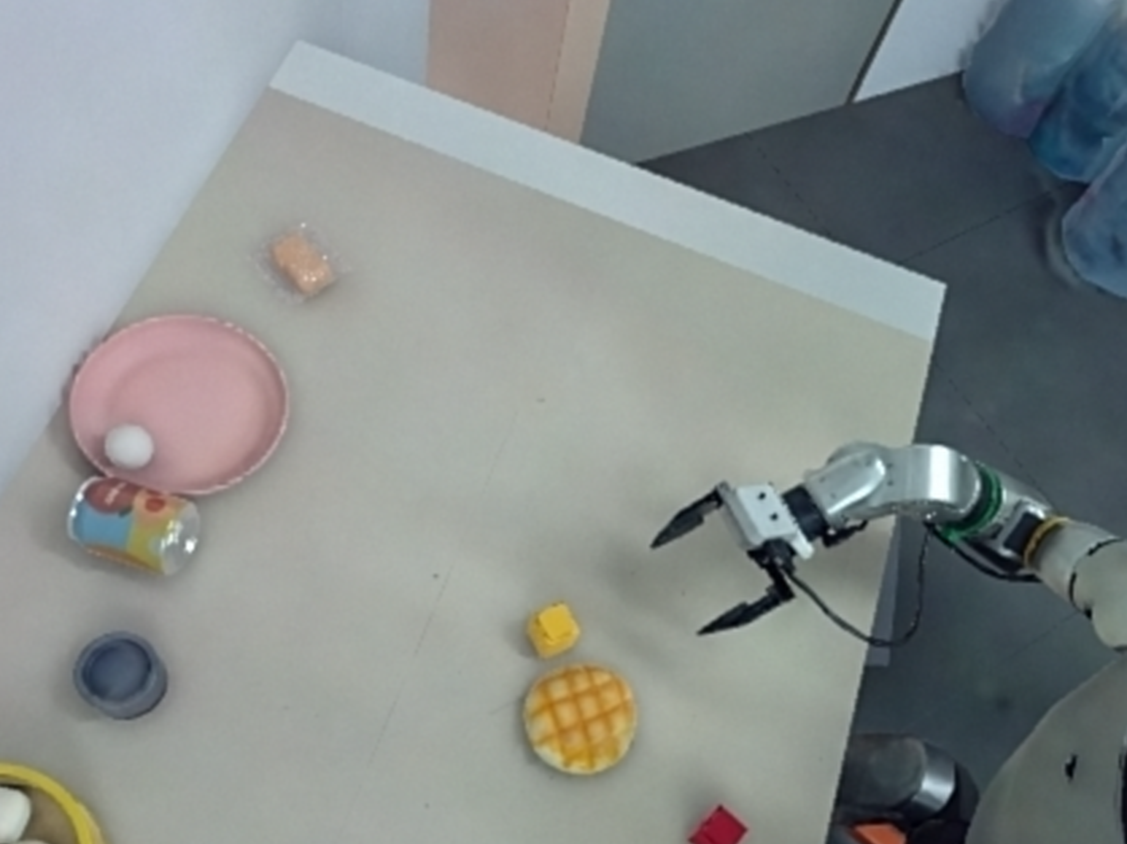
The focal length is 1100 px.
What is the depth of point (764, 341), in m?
1.191
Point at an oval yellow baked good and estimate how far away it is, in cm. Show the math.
Position in the image: (589, 737)
Edges: (579, 663), (579, 773)
Size in the image = 773 - 663 = 110 px
True size: about 9.7 cm
Depth = focal length * true size / size in the image = 1100 * 9.7 / 110 = 97.0 cm
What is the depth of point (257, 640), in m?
0.966
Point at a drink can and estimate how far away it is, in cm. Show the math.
Position in the image: (130, 508)
Edges: (121, 560), (145, 488)
Size in the image = sqrt((145 - 121)^2 + (560 - 488)^2) = 76 px
True size: about 6.5 cm
Depth = focal length * true size / size in the image = 1100 * 6.5 / 76 = 94.1 cm
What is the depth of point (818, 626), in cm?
106.3
